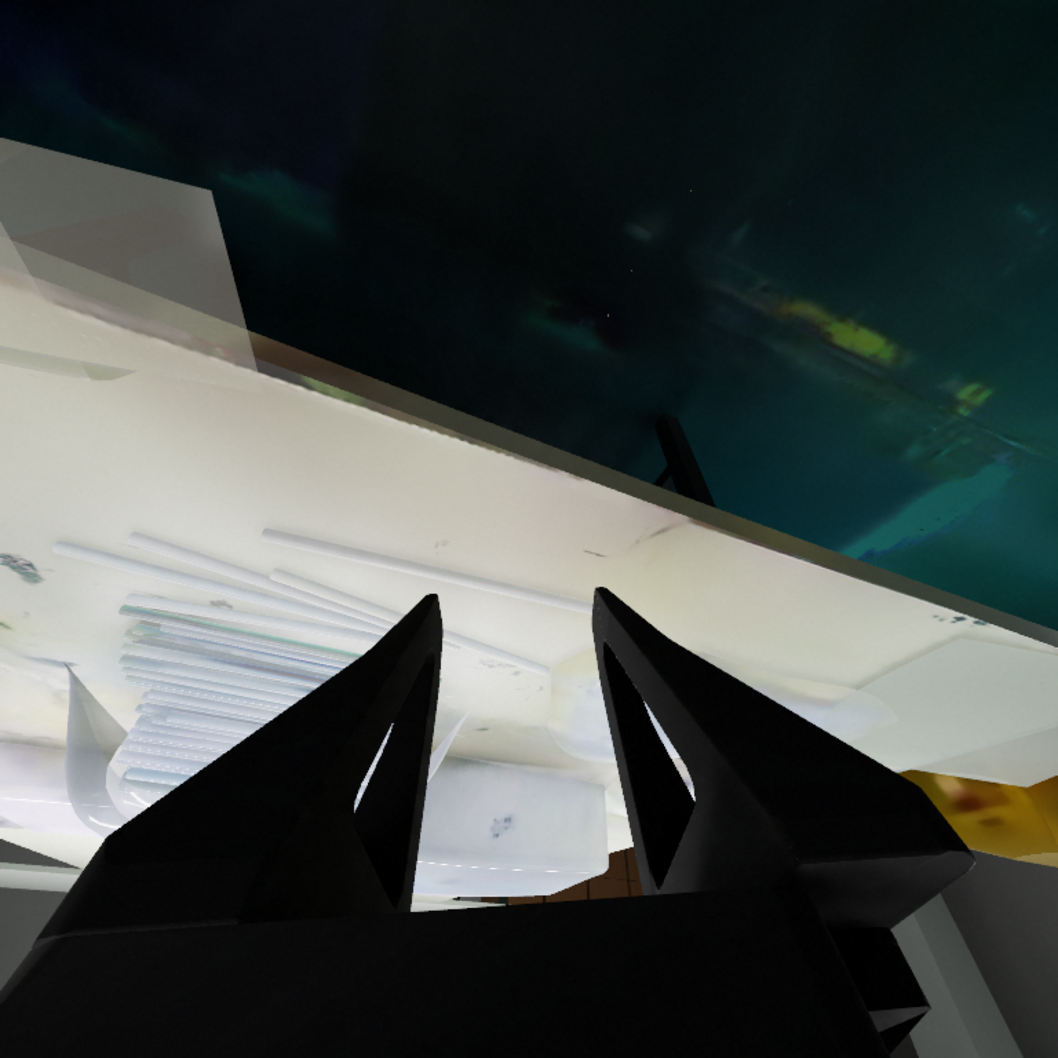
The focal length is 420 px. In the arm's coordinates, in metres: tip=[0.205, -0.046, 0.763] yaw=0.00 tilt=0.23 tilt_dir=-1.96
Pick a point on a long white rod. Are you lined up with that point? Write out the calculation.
Long white rod: pixel (229, 571)
Where the gripper would land: (545, 200)
Gap right in the picture ≈ -0.182 m
Gap up in the picture ≈ -0.100 m
Picture right, in the arm's axes = (cos(yaw), sin(yaw)) = (cos(0.00), sin(0.00)) = (1.000, 0.000)
Picture up, in the arm's axes = (-sin(yaw), cos(yaw)) = (0.000, 1.000)
Move = gap right · picture right + gap up · picture up = -0.182 · (1.000, 0.000) + (-0.100) · (0.000, 1.000) = (-0.182, -0.100) m
New position = tip + move = (0.205, -0.046) + (-0.182, -0.100) = (0.023, -0.146) m
Distance to move = √((-0.182)² + (-0.100)²) = 0.208 m
Lined up (within 0.02 m)? 0.208 ≥ 0.02, so no
